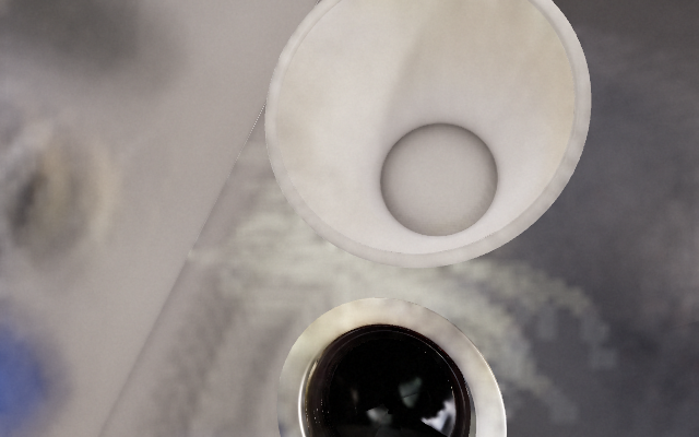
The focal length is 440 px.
the white patterned paper cup seen at (419, 117) depth estimate (millimetres) = 218
the surface at (682, 113) camera depth (millimetres) = 207
camera depth of the surface at (62, 364) (millimetres) = 196
camera-to-surface at (571, 4) distance (millimetres) = 224
camera-to-surface at (221, 13) distance (millimetres) = 189
